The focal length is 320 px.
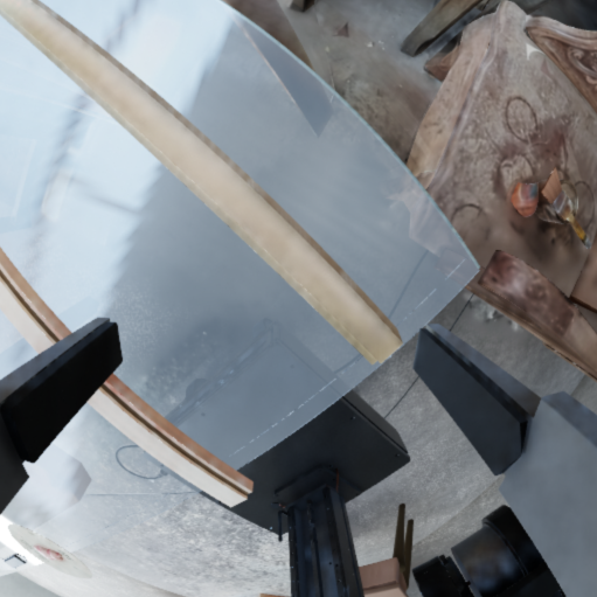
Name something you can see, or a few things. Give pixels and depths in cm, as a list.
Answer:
- yellow wooden strip (335, 304): 10.4 cm
- long pale wooden strip (34, 320): 9.7 cm
- round cream disc (71, 561): 17.2 cm

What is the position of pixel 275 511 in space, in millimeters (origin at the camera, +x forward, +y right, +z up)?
(821, -55, -636)

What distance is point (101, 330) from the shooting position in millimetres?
71

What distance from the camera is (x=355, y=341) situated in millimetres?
112

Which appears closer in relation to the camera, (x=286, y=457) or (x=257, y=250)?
(x=257, y=250)

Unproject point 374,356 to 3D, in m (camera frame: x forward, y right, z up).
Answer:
(0.111, 0.027, -0.021)

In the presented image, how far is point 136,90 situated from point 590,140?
3.020 ft

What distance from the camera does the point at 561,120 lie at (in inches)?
18.57

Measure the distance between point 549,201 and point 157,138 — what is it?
644 mm

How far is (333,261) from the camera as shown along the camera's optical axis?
0.107 meters

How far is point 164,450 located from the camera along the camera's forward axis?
0.388 ft

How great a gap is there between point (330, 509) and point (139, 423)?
721mm

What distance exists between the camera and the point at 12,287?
9.4 centimetres

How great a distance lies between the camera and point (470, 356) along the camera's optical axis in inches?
2.56

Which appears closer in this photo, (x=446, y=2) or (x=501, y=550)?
(x=501, y=550)

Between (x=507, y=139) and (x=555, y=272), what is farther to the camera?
(x=555, y=272)

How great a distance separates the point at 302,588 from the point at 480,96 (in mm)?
1062

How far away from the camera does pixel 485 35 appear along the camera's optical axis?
44.3 centimetres
